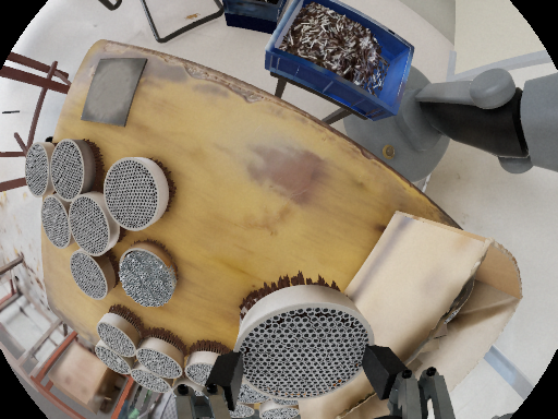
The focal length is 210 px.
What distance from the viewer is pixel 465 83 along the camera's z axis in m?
0.396

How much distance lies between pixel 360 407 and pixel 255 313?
15.28 inches

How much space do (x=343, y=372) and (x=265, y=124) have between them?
26.9 centimetres

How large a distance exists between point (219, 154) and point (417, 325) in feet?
1.004

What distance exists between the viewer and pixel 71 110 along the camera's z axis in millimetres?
215

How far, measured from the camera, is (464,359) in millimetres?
237

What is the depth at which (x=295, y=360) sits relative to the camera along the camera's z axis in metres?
0.108

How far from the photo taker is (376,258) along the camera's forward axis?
29.3 cm

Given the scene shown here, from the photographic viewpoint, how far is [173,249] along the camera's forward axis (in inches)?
11.17

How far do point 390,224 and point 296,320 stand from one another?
0.832 feet

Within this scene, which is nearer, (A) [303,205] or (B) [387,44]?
(A) [303,205]

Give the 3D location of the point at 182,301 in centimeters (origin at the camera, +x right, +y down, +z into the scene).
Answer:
(-15.8, 15.0, 30.4)

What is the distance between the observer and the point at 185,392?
0.203 ft

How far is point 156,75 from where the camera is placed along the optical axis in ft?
0.744

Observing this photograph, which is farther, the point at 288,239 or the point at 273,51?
the point at 273,51

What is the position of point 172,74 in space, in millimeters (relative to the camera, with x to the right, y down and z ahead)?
(-146, -185, 230)

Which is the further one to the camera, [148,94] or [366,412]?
[366,412]
